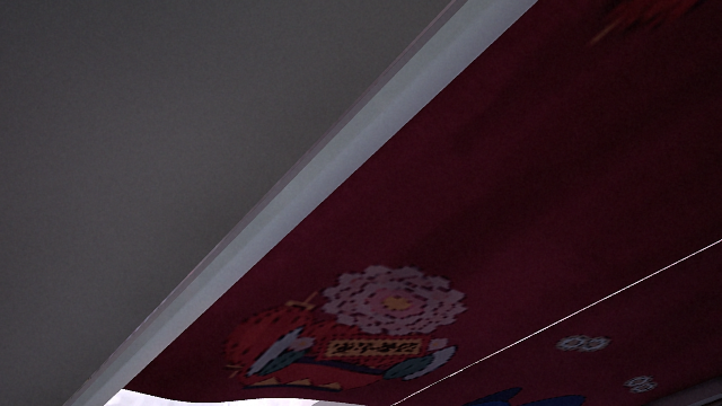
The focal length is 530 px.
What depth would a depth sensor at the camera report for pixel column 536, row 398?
81.0 cm.
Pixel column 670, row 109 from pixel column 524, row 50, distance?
13.2 cm.
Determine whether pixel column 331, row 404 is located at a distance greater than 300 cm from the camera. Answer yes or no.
No.
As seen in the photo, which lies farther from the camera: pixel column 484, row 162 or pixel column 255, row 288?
Pixel column 255, row 288.
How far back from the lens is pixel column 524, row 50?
33.6 cm.
